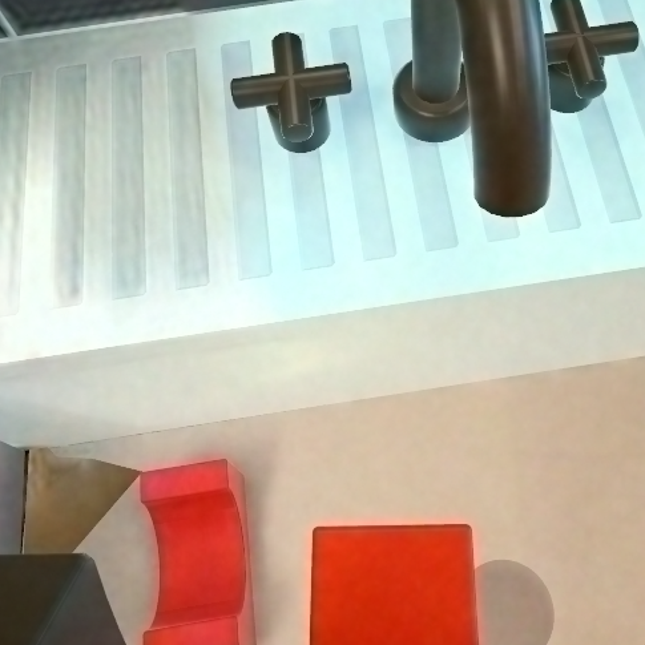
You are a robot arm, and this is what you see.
camera depth of the spot at x=482, y=36: 5 inches
the red block @ x=217, y=535 camera range: 11 inches
the spot at x=301, y=136 camera depth: 9 inches
the spot at x=585, y=39 distance to camera: 8 inches
which farther the spot at x=36, y=474 or the spot at x=432, y=596: the spot at x=36, y=474
depth reading for the spot at x=483, y=56: 5 inches
the spot at x=87, y=520 depth (from camera): 12 inches
